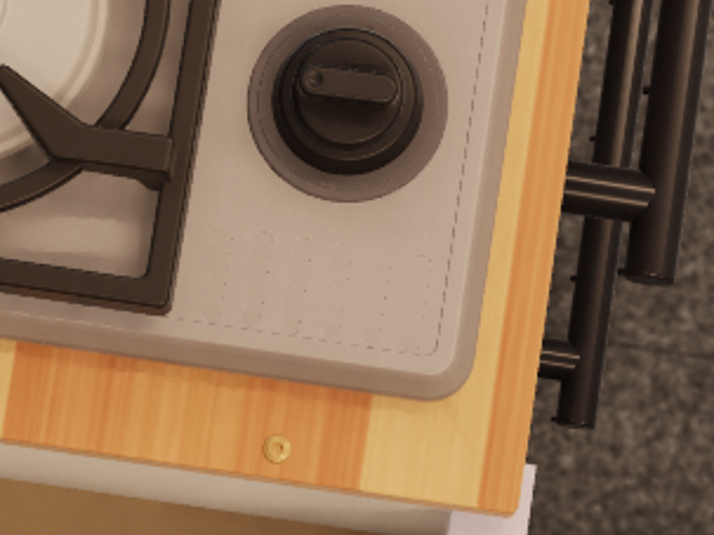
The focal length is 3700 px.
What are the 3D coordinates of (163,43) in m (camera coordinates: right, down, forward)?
(-0.046, -0.053, 0.882)

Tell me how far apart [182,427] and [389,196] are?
0.245 feet

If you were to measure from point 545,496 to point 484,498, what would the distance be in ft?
1.74

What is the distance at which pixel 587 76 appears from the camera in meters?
1.45

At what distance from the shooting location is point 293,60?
0.88 meters

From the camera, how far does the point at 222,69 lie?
35.21 inches

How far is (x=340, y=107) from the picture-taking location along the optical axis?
2.880 feet

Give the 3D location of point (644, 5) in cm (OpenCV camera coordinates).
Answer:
(9.8, -8.9, 126.4)

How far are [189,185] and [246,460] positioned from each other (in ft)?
0.22

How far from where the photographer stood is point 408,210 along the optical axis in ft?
2.92

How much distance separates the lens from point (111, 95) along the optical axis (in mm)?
893

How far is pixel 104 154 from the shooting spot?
871 mm

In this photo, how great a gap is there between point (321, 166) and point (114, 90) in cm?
5.4

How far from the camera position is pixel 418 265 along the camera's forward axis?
88.7 centimetres
